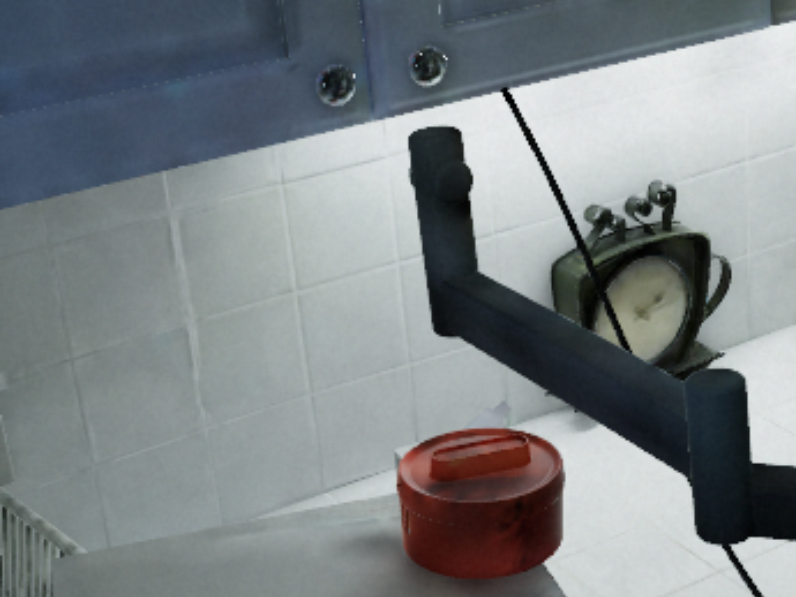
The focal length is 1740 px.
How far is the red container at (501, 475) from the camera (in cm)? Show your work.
Actual size ≈ 11.7 cm
Edges: (399, 503), (562, 503)
Size in the image = 562 - 399 = 163 px
Distance = focal length * actual size / size in the image = 1740 * 11.7 / 163 = 124.9 cm
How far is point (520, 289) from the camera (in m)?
1.82
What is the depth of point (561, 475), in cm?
125.9
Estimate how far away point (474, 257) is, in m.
0.90
